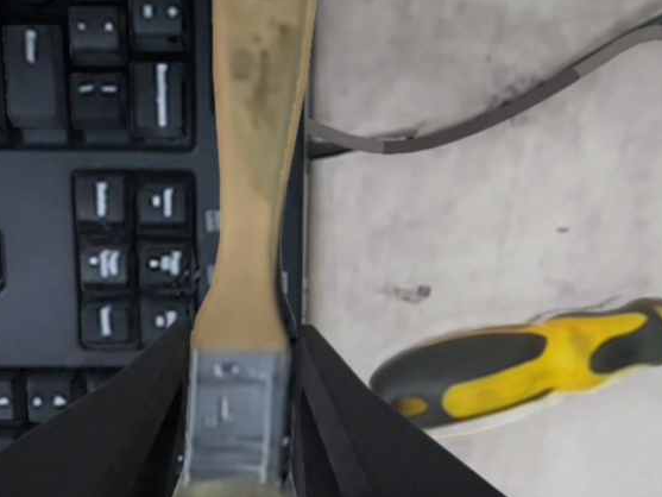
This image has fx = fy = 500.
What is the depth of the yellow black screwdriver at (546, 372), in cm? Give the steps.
Actual span: about 2.6 cm
Edge pixels: (535, 323), (553, 404)
Span in the image = sqrt((553 - 535)^2 + (404 - 323)^2) = 83 px
Distance from the camera = focal length * actual span / span in the image = 500 * 2.6 / 83 = 15.7 cm
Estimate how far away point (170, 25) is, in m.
0.148
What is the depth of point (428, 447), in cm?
6.5
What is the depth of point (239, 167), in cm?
11.0
